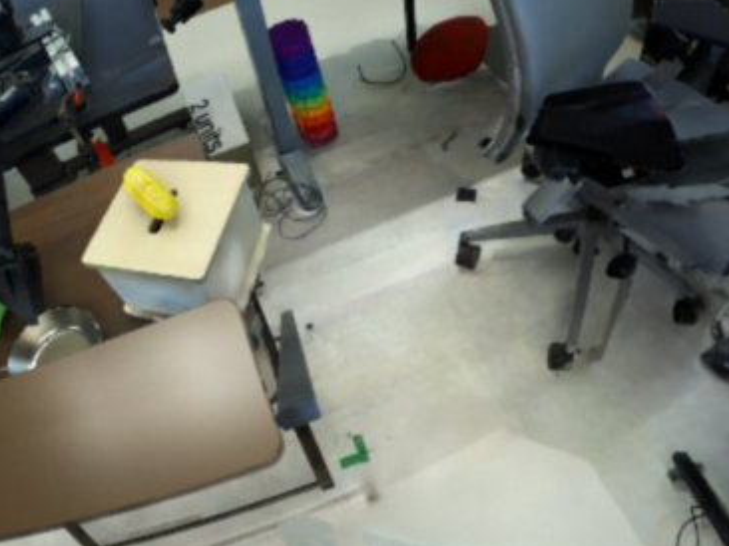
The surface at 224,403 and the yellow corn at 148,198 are 23.1 cm apart.
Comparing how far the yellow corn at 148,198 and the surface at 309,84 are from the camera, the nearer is the yellow corn at 148,198.
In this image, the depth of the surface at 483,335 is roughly 128.6 cm.
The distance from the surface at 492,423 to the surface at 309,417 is 89.3 cm.
